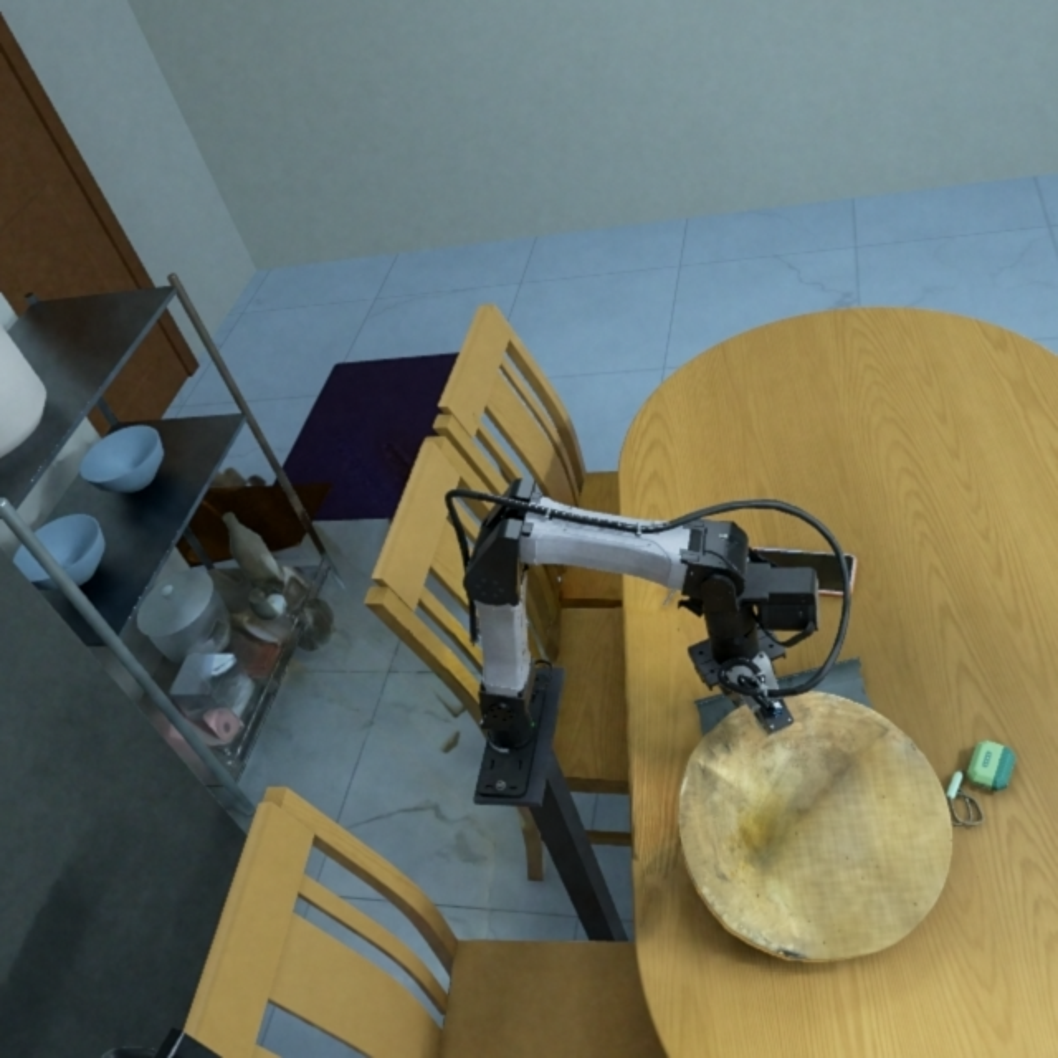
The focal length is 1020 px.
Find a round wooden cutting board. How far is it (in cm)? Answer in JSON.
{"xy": [876, 825], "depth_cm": 116.5}
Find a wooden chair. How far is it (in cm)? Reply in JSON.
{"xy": [298, 964], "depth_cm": 126.2}
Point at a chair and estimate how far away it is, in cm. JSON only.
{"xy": [485, 362], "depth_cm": 196.3}
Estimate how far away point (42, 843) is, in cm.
159.4
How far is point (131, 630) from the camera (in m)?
2.752
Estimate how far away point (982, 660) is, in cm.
138.0
